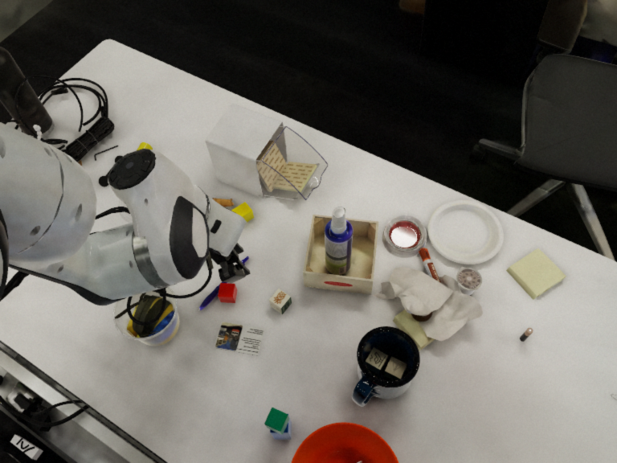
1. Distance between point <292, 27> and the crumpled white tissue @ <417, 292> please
About 1994 millimetres
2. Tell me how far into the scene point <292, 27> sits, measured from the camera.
About 2633 millimetres
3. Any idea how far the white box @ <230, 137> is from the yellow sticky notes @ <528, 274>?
About 648 millimetres
